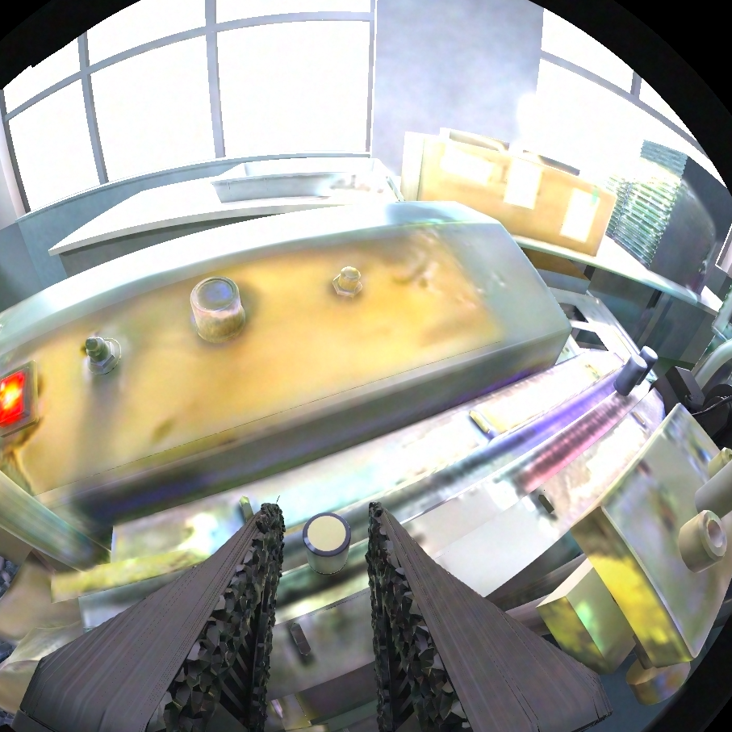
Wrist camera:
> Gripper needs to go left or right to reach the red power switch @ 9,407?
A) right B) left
B)
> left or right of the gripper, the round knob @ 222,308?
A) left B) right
A)
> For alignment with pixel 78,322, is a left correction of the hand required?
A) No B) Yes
B)
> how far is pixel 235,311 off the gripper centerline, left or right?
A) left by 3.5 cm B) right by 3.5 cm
A)
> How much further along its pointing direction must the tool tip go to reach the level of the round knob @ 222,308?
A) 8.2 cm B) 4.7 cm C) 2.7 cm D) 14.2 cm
B)
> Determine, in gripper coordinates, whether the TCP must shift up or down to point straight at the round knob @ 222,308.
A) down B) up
B)
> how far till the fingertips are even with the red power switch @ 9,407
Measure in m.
0.017 m
